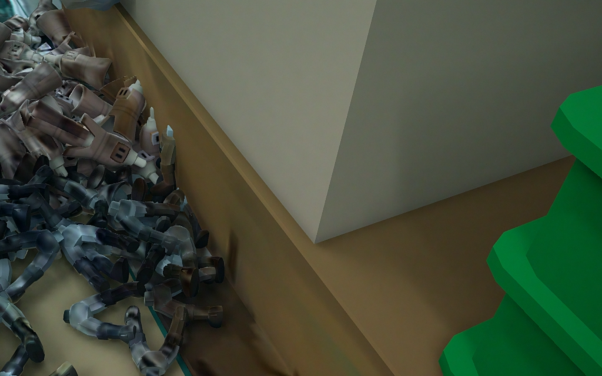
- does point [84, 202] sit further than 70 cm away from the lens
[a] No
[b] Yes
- a
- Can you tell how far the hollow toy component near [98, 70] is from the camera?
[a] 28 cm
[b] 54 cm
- b
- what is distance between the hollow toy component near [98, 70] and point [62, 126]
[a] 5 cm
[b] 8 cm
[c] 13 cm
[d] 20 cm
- b
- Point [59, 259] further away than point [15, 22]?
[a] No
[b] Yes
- a
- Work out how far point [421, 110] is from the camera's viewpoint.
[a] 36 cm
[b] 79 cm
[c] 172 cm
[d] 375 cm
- a
